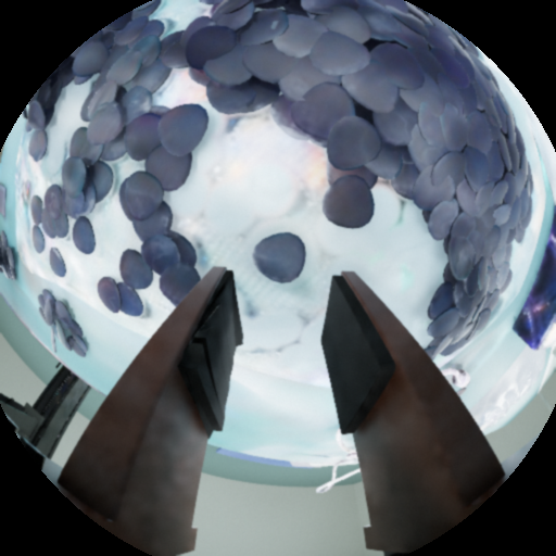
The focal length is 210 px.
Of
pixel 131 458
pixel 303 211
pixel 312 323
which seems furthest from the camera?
pixel 312 323

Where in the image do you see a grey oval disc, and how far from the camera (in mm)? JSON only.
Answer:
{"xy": [112, 122], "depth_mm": 47}

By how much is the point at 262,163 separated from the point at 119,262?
75mm

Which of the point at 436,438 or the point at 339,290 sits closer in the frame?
the point at 436,438

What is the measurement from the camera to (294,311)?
0.293ft

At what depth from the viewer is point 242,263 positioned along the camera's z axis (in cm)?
8.0

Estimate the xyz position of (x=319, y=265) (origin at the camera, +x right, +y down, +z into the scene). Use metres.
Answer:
(0.016, -0.005, 0.081)

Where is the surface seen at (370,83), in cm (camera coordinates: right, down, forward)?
(2.8, -5.8, 3.9)

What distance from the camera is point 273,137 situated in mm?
61

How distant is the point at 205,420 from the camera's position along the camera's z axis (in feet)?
0.11

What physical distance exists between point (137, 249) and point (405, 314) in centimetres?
13.0

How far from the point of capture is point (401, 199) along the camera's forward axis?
0.07 meters

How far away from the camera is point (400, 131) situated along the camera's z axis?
47mm

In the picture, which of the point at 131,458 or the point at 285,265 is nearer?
the point at 131,458

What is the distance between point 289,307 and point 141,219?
0.233 ft

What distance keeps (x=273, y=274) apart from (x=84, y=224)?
95 mm

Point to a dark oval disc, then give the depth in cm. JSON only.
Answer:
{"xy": [175, 274], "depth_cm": 7.6}

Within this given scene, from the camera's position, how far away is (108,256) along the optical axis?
78mm

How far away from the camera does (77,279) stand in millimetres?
83
